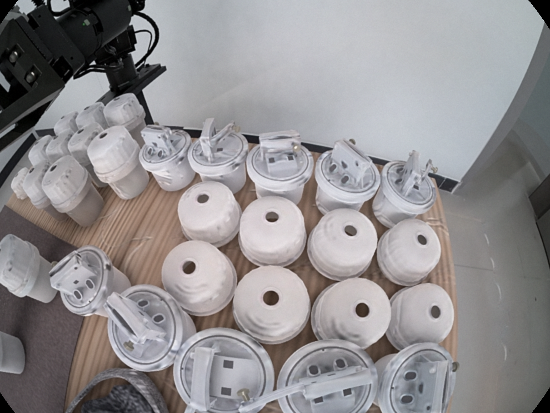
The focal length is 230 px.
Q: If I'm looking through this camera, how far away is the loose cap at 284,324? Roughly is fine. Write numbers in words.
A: Eleven centimetres
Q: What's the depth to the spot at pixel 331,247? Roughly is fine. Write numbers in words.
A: Thirteen centimetres
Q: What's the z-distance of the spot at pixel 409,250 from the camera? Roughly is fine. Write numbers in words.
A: Thirteen centimetres
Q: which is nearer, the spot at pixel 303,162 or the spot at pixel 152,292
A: The spot at pixel 152,292
